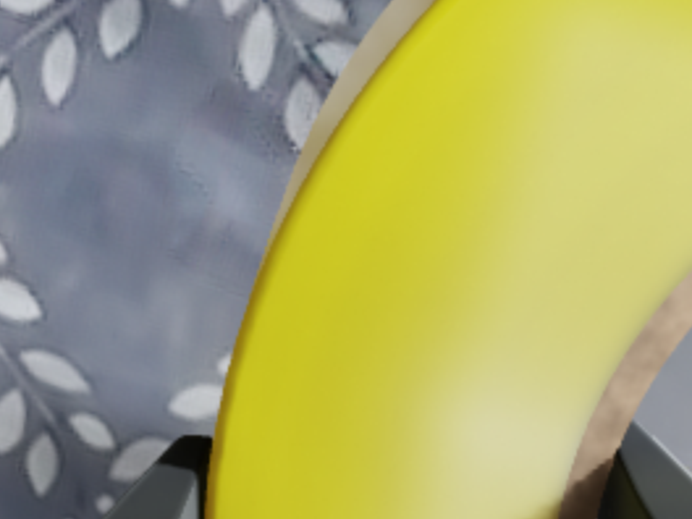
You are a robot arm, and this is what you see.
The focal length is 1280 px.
What's the range from the camera to the surface at 250,61 (centimetres)? Digits only.
Answer: 20.6
is the surface at 103,501 behind the surface at 551,263 depth-wise
Answer yes or no.
Answer: yes
From the camera's point of view, which is nearer: the surface at 211,266 or the surface at 342,302?
Answer: surface at 342,302
distance the surface at 342,302 and the surface at 211,266
[centimetres] Digits only.
Answer: 12.0
